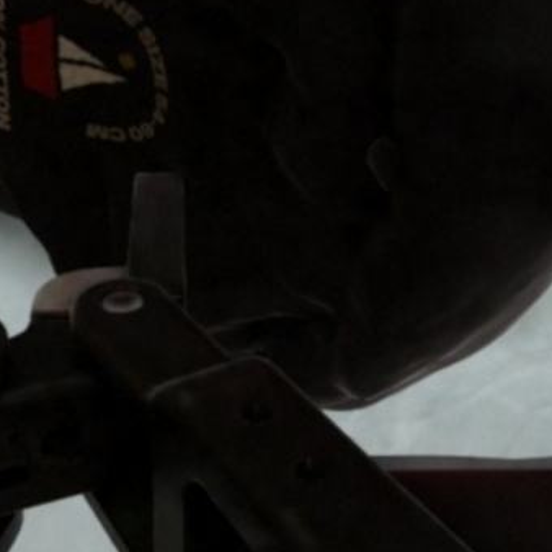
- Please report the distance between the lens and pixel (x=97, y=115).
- 28.9 cm from the camera.
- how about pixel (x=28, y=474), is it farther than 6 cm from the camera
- yes
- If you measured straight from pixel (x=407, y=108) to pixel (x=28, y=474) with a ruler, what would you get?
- Best guess: 13.6 cm.
